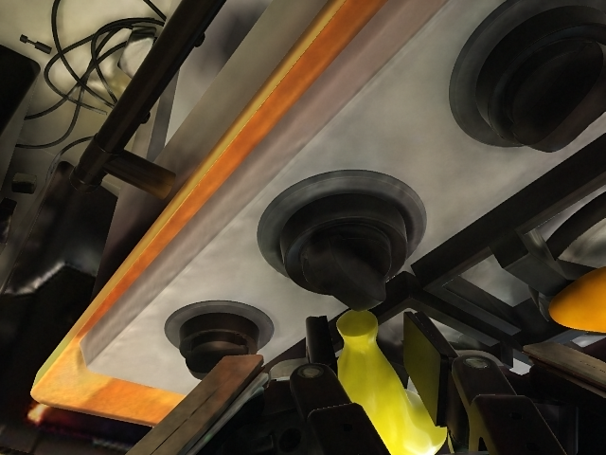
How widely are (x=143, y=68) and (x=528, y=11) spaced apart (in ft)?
0.490

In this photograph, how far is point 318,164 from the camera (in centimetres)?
14.7

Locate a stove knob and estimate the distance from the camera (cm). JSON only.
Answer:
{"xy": [528, 106], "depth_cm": 12.1}

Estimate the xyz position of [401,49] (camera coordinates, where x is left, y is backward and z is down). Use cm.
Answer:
(-2.5, -12.1, -4.5)

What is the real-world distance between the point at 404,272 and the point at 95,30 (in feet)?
2.218

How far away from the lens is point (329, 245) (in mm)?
147

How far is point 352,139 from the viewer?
0.141 m

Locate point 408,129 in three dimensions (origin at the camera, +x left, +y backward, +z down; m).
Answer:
(-0.031, -0.139, -0.029)

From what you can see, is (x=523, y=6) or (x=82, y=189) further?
(x=82, y=189)

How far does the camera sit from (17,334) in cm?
63.2

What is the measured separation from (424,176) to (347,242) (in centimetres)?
3.3

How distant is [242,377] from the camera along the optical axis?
11.2cm

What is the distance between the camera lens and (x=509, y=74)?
120 mm

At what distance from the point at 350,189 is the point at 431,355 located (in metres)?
0.056

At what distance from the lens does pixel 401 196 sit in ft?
0.513

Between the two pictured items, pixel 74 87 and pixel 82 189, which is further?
pixel 74 87

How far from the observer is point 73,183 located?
9.43 inches
